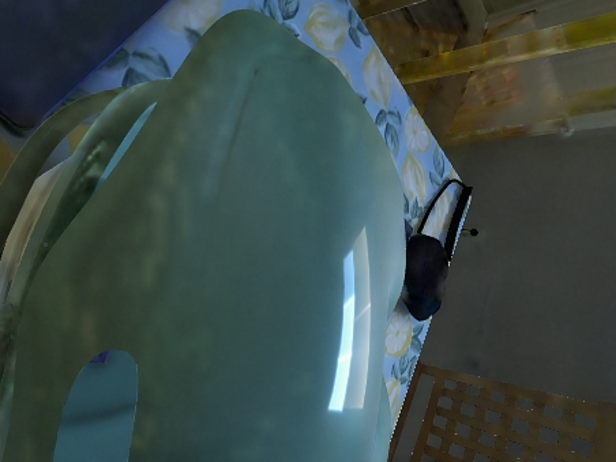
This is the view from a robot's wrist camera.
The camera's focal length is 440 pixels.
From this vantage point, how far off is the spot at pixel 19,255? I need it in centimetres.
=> approx. 27 cm
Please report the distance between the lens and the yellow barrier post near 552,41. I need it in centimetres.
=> approx. 117 cm
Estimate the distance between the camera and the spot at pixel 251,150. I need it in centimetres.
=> approx. 15 cm
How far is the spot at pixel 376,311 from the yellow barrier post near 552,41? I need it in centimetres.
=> approx. 128 cm
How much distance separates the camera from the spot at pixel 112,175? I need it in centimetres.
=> approx. 13 cm
